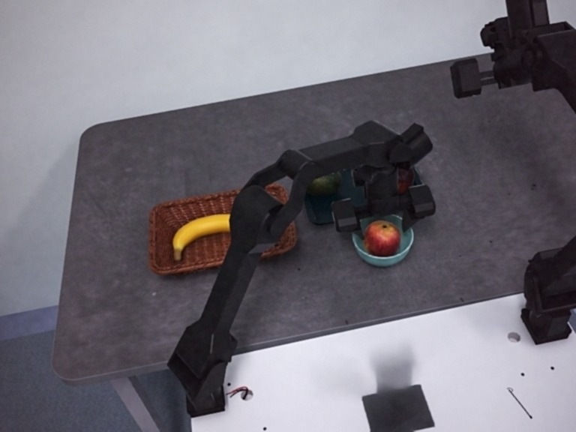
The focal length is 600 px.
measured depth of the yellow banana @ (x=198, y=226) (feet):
4.1
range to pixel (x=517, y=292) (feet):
3.7
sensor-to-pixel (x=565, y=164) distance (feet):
4.4
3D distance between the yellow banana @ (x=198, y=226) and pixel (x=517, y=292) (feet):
2.1
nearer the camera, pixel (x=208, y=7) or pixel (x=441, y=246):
pixel (x=441, y=246)
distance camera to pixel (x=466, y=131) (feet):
4.8
